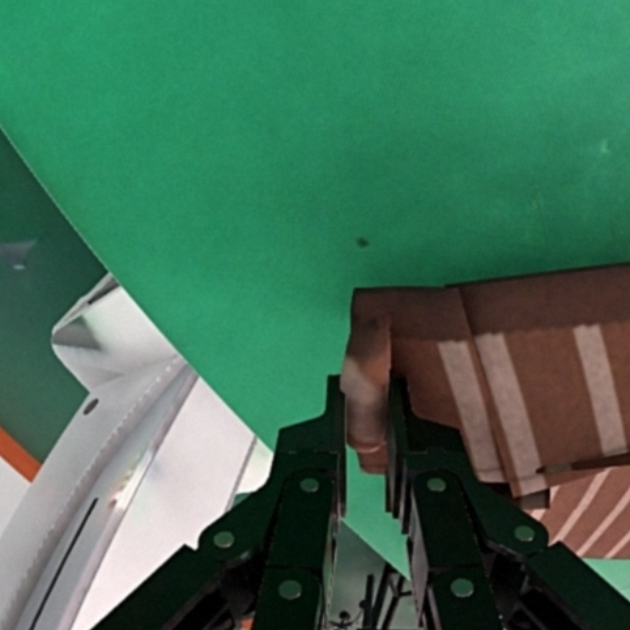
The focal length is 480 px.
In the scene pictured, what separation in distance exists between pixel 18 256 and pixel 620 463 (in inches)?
57.15

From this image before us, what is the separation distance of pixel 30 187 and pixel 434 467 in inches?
49.53

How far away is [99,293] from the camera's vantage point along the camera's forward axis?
88.2cm

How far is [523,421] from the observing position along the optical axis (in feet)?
0.41

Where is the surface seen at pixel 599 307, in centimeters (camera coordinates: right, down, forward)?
(7.6, -0.3, 11.4)

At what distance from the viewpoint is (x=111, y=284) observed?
876 mm

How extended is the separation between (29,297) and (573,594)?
1533 millimetres

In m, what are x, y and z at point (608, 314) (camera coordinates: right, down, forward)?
(0.078, -0.001, 0.113)

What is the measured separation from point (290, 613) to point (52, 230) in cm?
127.4

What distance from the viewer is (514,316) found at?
122mm

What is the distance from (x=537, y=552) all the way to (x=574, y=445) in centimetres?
5.6

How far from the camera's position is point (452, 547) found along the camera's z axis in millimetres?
78

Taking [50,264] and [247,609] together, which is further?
[50,264]

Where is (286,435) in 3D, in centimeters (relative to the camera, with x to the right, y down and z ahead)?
(-0.7, 2.9, 11.2)

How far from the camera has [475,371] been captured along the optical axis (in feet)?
0.41

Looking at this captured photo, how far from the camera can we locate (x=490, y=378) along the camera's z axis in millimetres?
126

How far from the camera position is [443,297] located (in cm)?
12.2

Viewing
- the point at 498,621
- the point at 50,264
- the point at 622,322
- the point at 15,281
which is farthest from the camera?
the point at 15,281

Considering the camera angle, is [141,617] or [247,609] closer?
[141,617]

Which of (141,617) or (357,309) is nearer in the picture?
(141,617)

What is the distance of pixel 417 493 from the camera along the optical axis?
0.302ft

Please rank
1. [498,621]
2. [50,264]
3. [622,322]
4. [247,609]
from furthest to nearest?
[50,264]
[622,322]
[247,609]
[498,621]

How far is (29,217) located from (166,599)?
4.280 feet
